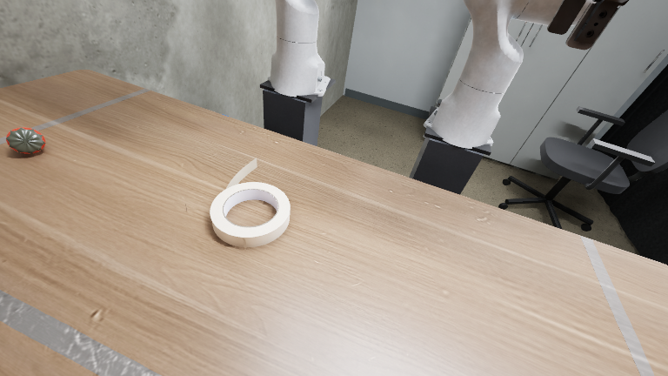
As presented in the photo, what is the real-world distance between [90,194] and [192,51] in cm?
85.7

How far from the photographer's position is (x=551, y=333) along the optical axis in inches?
13.75

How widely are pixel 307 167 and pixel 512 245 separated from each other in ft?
1.29

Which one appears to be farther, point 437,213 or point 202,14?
point 202,14

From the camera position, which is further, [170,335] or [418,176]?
[418,176]

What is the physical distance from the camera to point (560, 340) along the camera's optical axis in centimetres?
34.4

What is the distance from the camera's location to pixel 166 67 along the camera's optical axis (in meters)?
0.97

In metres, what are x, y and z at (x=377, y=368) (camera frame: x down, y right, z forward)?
(0.196, 0.047, 0.291)

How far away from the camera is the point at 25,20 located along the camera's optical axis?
0.61 m

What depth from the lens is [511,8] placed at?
0.52m

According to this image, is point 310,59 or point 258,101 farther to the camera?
point 258,101

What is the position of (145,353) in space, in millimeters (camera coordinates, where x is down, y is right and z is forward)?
(168, -191, 273)

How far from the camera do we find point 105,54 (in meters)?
0.78

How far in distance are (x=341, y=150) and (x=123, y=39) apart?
1656mm

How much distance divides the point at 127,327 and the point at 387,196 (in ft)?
1.36

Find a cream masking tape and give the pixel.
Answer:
(254, 235)

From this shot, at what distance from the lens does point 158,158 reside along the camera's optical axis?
499 mm

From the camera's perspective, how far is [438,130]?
0.72 metres
